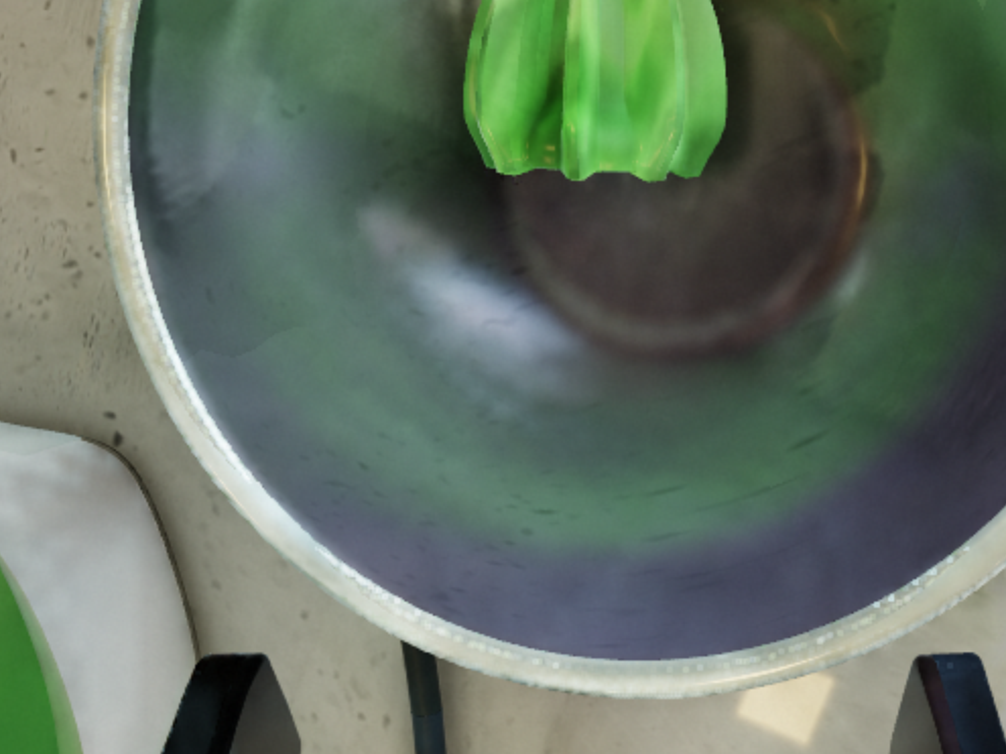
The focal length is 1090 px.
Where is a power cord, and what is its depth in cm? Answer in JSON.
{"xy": [421, 683], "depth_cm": 28.4}
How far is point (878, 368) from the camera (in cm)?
24.3
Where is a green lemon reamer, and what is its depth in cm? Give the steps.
Position in the image: (551, 64)
Endpoints: (471, 37), (721, 37)
Apparent size = 721 - 471 = 250 px
Real size: about 5.4 cm
Distance = focal length * real size / apparent size = 1090 * 5.4 / 250 = 23.5 cm
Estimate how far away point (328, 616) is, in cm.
30.2
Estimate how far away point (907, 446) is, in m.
0.226
